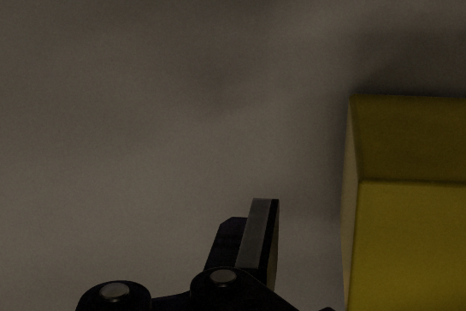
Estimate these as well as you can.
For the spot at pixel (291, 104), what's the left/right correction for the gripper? Left: 41 mm
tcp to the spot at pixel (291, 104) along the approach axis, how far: About 28 mm
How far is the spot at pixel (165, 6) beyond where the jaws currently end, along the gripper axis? About 22 mm
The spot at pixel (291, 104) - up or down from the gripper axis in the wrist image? Up
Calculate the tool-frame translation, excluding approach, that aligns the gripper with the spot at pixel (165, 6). Left: 76 mm, then up: 54 mm
